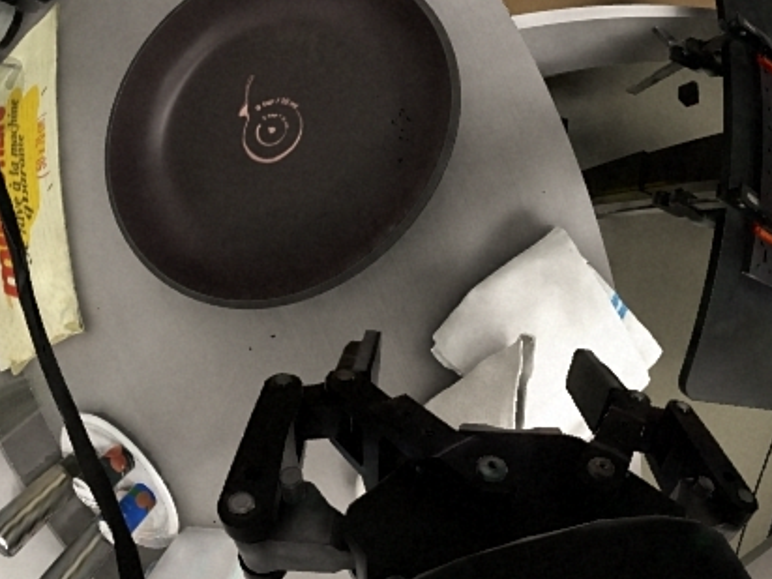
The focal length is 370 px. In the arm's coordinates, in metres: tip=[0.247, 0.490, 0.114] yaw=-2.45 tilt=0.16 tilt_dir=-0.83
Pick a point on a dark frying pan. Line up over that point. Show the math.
Dark frying pan: at (321, 81)
Spot straight below the gripper: (448, 295)
Error right in the image ≈ -0.129 m
Error up in the image ≈ 0.183 m
Image right, in the arm's axes = (cos(yaw), sin(yaw)) = (cos(-2.45), sin(-2.45)) = (-0.770, -0.638)
Image up, in the arm's axes = (-sin(yaw), cos(yaw)) = (0.638, -0.770)
Move = error right × image right + error up × image up = -0.129 × (-0.770, -0.638) + 0.183 × (0.638, -0.770) = (0.216, -0.059) m
New position = tip + move = (0.247, 0.490) + (0.216, -0.059) = (0.463, 0.431) m
Length of the move = √(0.216² + (-0.059)²) = 0.224 m
Lined up before moving (within 0.02 m)? 0.224 ≥ 0.02, so no
